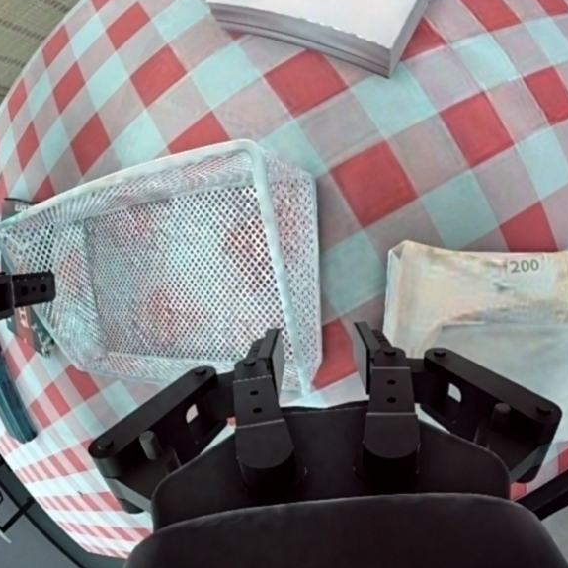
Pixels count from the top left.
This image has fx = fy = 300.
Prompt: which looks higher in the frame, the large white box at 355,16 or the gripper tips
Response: the large white box at 355,16

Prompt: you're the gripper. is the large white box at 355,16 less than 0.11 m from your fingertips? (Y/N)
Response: N

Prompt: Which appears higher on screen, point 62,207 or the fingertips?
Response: point 62,207

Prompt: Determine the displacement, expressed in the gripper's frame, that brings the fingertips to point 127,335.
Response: left by 0.151 m, down by 0.023 m, forward by 0.061 m

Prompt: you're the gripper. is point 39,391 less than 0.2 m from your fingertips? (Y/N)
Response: N

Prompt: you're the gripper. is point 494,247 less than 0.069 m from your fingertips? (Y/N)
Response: N

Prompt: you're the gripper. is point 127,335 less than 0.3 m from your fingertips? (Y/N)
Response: Y

